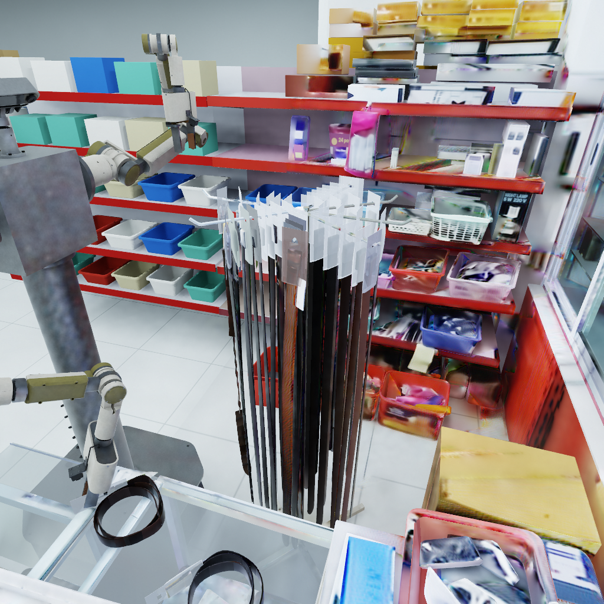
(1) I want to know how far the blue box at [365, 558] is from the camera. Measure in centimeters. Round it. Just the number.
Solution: 78
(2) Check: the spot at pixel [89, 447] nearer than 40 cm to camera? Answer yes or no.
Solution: no
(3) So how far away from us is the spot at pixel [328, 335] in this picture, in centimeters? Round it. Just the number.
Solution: 118
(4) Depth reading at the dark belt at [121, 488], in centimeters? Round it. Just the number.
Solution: 104
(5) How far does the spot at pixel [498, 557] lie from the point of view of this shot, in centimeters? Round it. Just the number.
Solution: 81
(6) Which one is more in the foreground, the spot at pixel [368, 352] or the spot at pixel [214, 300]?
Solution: spot at pixel [368, 352]
